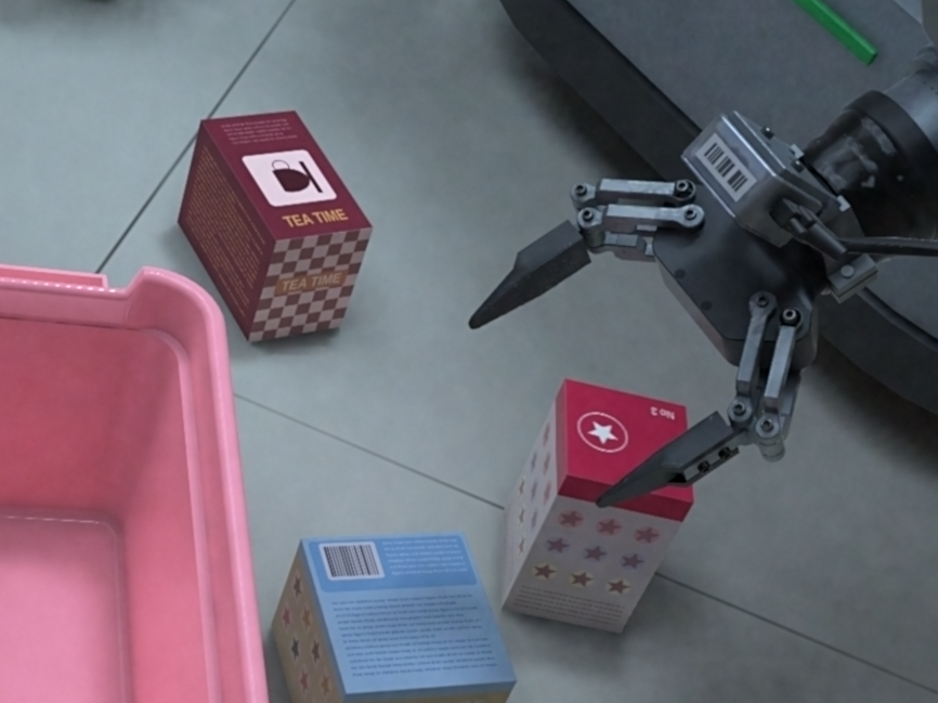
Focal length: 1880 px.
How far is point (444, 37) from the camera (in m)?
1.34
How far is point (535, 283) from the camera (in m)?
0.80
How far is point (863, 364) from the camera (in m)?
1.13
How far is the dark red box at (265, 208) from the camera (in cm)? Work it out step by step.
Real size ≈ 13.8 cm
Edge pixels: (212, 118), (335, 327)
Size in pixels = √((335 - 212)² + (327 - 118)²) = 243 px
Depth = focal length × real size / size in pixels = 1880 × 13.8 / 243 = 106.8 cm
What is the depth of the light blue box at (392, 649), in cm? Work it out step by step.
Real size ≈ 11.3 cm
Edge pixels: (280, 660), (502, 639)
Size in pixels = √((502 - 280)² + (660 - 639)²) = 223 px
Depth = focal length × real size / size in pixels = 1880 × 11.3 / 223 = 95.3 cm
